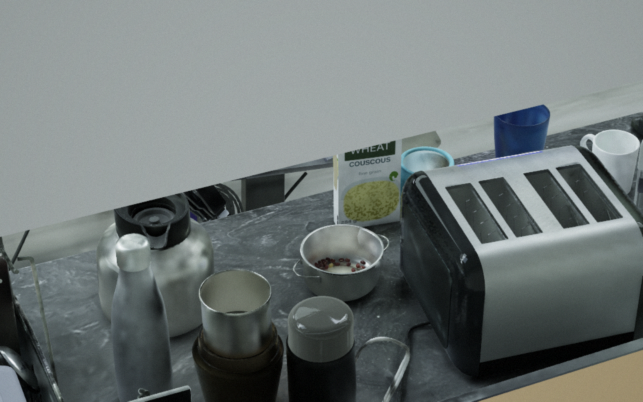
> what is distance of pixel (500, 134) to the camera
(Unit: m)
2.26
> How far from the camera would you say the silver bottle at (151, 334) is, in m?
1.80
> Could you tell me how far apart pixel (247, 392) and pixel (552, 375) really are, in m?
0.37
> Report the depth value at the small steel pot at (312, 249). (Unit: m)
2.12
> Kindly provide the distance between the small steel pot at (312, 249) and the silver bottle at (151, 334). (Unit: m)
0.39
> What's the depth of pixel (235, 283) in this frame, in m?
1.82
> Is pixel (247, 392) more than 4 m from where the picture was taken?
no
